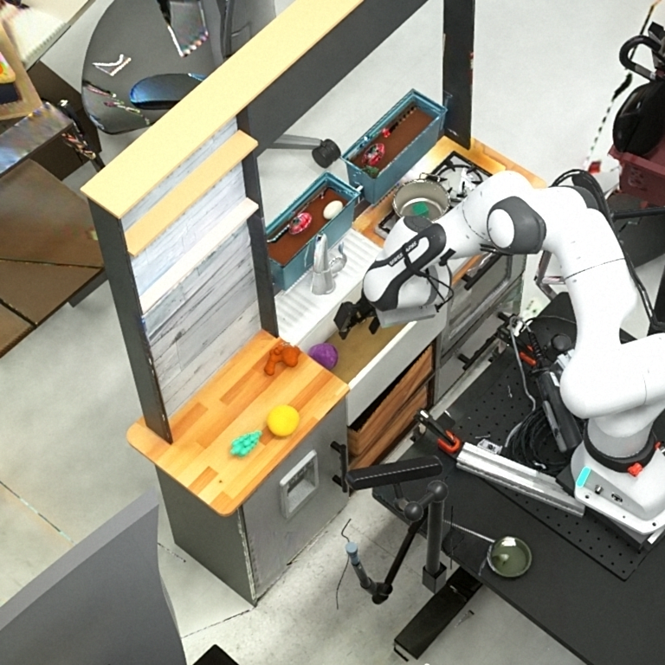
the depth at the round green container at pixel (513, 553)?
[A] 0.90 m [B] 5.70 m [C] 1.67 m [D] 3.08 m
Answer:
D
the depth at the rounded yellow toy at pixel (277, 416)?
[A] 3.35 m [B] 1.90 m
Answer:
A
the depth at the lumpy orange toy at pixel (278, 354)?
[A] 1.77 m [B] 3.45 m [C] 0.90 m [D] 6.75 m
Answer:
B
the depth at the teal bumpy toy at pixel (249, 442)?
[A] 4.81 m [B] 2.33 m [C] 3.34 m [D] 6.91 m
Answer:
C
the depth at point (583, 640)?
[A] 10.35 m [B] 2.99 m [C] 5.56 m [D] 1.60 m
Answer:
B
